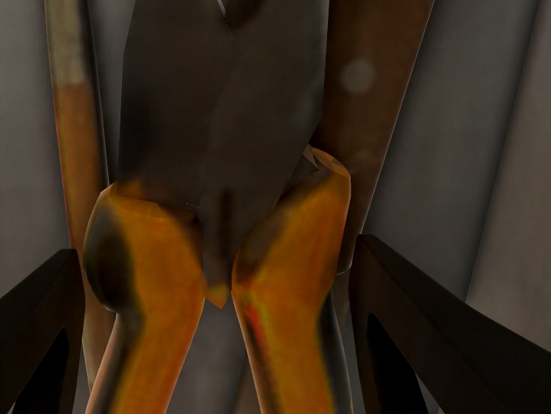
### I want the one farther from the camera, the surface at <377, 107> or the surface at <217, 172>.
the surface at <377, 107>

### I want the one farther from the camera, the surface at <189, 302> or the surface at <469, 78>.
the surface at <469, 78>

### Find the depth of the surface at <199, 255>. [cm]
10.4 cm

### the surface at <62, 59> vs the surface at <253, 74>, which is further away
the surface at <62, 59>

